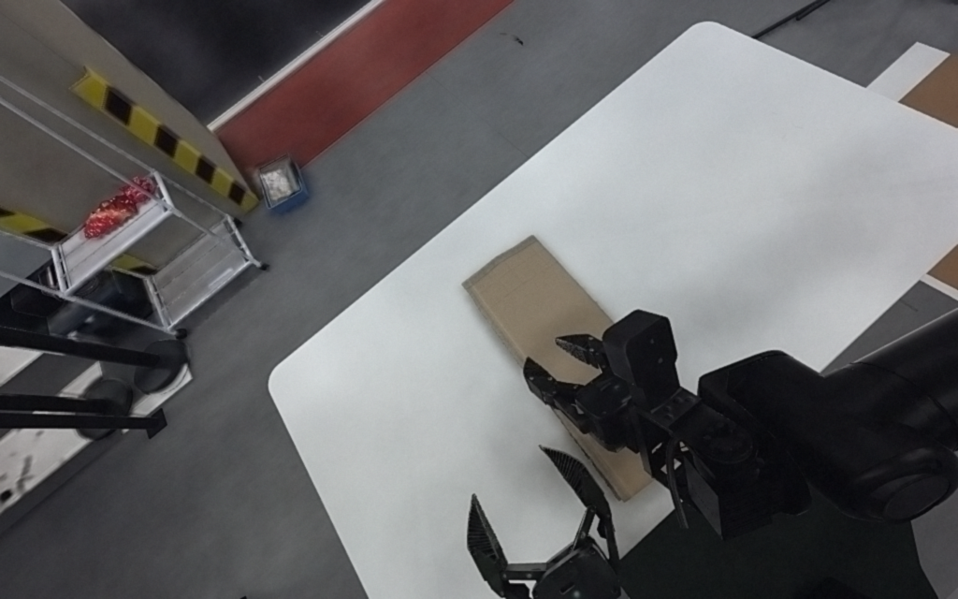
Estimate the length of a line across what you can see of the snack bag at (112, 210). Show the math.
True size ≈ 23.2 cm
Endpoints: (85, 227), (132, 200)
Apparent size = sqrt((132 - 85)^2 + (227 - 200)^2) = 54 px
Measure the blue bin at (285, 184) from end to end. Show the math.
True size ≈ 22.8 cm
Endpoints: (263, 193), (301, 174)
Apparent size = sqrt((301 - 263)^2 + (193 - 174)^2) = 42 px
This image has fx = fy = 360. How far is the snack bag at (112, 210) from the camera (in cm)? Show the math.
Depth = focal length * true size / apparent size = 360 * 23.2 / 54 = 154.7 cm
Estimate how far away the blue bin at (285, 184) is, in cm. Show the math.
Depth = focal length * true size / apparent size = 360 * 22.8 / 42 = 195.4 cm
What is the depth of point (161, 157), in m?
1.60
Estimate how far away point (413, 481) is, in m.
0.57
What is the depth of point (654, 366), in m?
0.28
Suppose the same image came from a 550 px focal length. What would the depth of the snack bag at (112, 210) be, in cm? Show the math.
Depth = focal length * true size / apparent size = 550 * 23.2 / 54 = 236.3 cm
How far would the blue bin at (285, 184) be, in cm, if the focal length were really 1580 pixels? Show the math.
Depth = focal length * true size / apparent size = 1580 * 22.8 / 42 = 857.7 cm
